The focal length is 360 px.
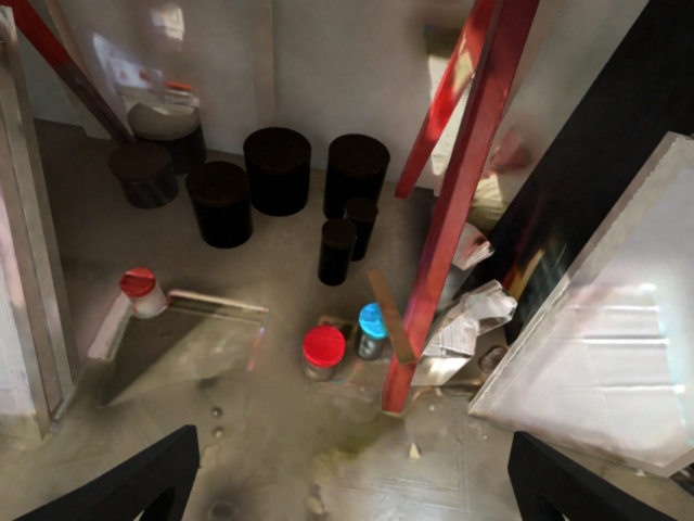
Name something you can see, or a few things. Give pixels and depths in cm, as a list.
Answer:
- jar (133, 282): 84.8 cm

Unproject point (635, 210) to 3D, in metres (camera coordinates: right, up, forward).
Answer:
(0.418, 0.073, 0.526)

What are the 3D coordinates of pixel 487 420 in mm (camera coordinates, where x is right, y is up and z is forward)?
(333, -379, 862)

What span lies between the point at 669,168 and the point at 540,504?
585 mm

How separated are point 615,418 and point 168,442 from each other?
0.961m

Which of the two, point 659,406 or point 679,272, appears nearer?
point 679,272

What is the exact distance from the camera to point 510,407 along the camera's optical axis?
82.0cm

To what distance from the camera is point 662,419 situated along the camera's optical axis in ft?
2.445

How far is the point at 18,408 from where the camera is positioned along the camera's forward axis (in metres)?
0.697

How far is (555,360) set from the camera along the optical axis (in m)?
0.716

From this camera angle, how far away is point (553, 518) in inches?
3.40

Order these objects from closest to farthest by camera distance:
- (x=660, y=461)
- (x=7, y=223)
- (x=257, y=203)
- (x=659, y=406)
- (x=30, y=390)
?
(x=7, y=223) → (x=30, y=390) → (x=659, y=406) → (x=660, y=461) → (x=257, y=203)

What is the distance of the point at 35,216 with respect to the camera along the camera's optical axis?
0.613 meters

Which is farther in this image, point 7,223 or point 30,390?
point 30,390

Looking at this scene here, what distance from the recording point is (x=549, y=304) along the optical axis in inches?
25.80

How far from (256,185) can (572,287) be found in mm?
845

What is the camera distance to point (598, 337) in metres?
0.664

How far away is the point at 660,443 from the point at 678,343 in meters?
0.306
